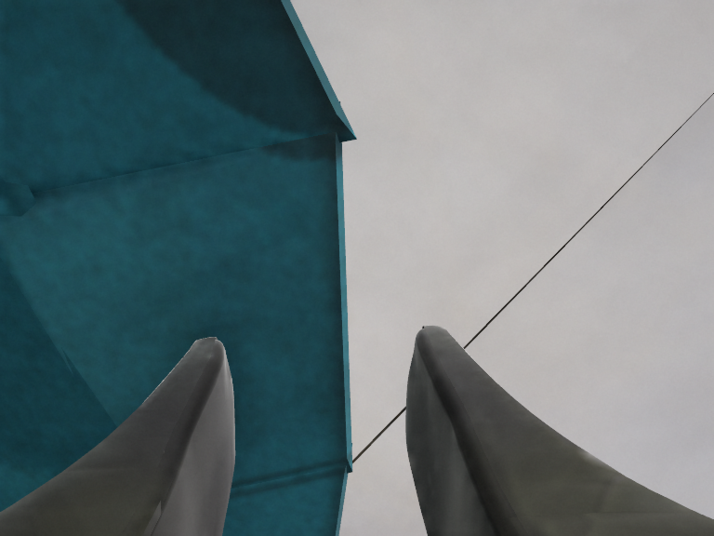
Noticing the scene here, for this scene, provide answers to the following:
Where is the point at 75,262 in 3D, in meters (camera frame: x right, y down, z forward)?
(-0.057, -0.001, 0.138)

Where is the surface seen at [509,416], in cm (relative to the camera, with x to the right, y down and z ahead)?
(1.9, 1.9, 8.5)

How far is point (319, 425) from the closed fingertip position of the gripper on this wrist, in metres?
0.037

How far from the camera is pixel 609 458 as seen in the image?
22.99 inches

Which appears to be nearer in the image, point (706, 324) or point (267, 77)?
point (267, 77)

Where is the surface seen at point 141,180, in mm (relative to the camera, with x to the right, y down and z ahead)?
(-42, -17, 131)

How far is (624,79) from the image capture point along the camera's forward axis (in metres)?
0.420

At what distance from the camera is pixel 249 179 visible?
0.429ft

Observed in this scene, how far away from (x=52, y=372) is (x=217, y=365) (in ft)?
0.208

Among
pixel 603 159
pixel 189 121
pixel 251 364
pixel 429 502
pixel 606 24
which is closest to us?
pixel 429 502

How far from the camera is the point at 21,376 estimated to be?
152 mm

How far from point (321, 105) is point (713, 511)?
24.79 inches

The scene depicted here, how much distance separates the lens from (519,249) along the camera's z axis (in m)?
0.487

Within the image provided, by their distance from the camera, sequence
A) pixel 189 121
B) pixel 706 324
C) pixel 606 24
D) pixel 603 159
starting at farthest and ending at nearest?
pixel 706 324 > pixel 603 159 > pixel 606 24 > pixel 189 121

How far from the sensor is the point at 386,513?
2.113ft

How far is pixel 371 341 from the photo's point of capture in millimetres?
541

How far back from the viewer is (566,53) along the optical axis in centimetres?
41.5

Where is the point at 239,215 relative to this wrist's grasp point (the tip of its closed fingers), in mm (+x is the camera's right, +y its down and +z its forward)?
(-17, -30, 12)

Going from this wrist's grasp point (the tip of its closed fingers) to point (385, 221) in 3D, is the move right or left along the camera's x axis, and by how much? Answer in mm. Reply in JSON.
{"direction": "right", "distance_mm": 27}

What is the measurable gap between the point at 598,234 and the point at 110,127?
0.414 m

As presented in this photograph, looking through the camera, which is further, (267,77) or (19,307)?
(19,307)

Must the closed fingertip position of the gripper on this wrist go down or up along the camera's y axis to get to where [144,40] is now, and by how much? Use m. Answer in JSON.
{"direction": "up", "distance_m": 0.060}

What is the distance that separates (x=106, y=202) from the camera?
13.2 cm

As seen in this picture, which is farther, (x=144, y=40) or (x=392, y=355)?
(x=392, y=355)

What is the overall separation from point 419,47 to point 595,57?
0.107 metres

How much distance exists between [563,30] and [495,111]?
0.204 feet
